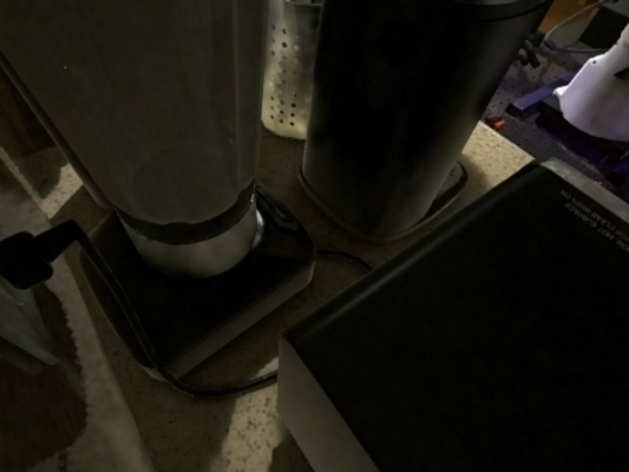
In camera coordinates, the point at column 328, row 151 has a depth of 385 mm.
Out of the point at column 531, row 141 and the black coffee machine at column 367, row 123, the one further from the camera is the point at column 531, row 141.
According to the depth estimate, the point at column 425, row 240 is 183 mm from the camera.
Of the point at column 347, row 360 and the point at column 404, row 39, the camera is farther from the point at column 404, row 39.
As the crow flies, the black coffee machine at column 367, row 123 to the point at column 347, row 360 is 235 mm.
